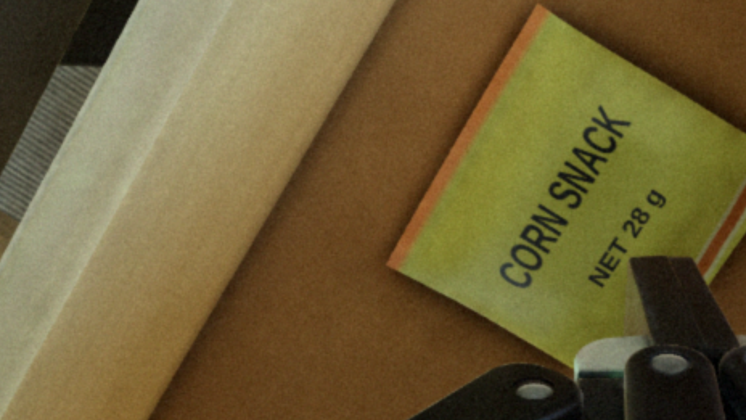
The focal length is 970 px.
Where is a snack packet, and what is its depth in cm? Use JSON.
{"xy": [492, 216], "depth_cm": 39.4}
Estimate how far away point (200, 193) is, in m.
0.303
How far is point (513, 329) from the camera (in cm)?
40.7
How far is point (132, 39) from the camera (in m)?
0.233
